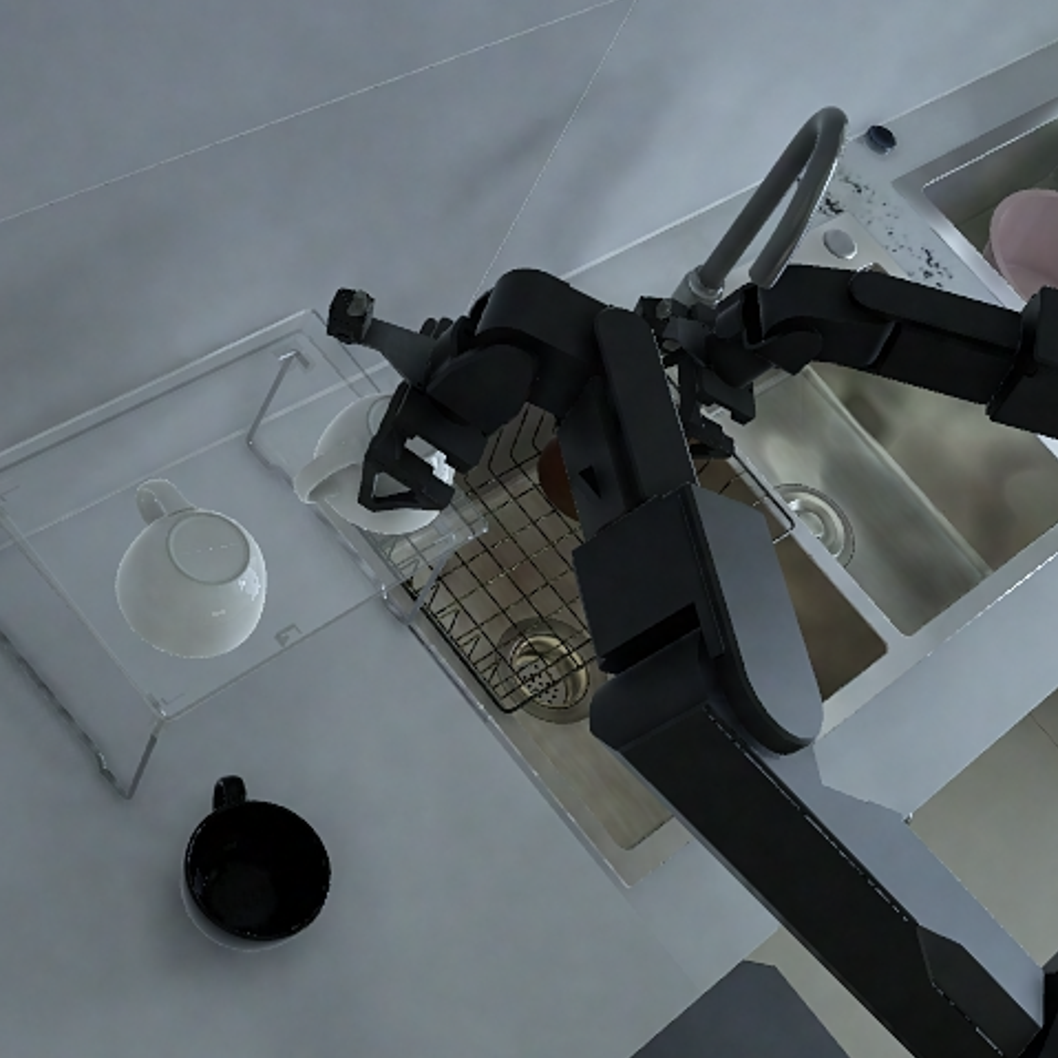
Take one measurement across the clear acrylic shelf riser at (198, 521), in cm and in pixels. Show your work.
Actual size: about 22.8 cm
Endpoints: (119, 395), (282, 655)
Size in pixels = sqrt((282 - 119)^2 + (655 - 395)^2) = 307 px
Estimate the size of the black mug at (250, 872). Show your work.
Actual size: about 10.7 cm
Endpoints: (208, 936), (292, 810)
Size in pixels = sqrt((292 - 208)^2 + (936 - 810)^2) = 151 px
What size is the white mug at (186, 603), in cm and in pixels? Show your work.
Actual size: about 10.1 cm
Endpoints: (174, 654), (209, 510)
Size in pixels = sqrt((209 - 174)^2 + (654 - 510)^2) = 148 px
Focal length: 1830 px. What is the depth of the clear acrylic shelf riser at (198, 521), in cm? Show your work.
Distance = focal length * actual size / size in pixels = 1830 * 22.8 / 307 = 135.9 cm
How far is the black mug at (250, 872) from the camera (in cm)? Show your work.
Distance = focal length * actual size / size in pixels = 1830 * 10.7 / 151 = 129.7 cm
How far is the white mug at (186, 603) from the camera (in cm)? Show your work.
Distance = focal length * actual size / size in pixels = 1830 * 10.1 / 148 = 124.9 cm
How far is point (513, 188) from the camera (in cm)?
151.4
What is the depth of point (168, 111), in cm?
106.9
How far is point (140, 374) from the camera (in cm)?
132.7
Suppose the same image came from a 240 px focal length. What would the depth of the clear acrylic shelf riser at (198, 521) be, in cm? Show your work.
Distance = focal length * actual size / size in pixels = 240 * 22.8 / 307 = 17.8 cm
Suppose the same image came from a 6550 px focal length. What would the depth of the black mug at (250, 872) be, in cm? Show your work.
Distance = focal length * actual size / size in pixels = 6550 * 10.7 / 151 = 464.1 cm
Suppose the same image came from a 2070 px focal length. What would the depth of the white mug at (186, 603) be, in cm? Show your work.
Distance = focal length * actual size / size in pixels = 2070 * 10.1 / 148 = 141.3 cm
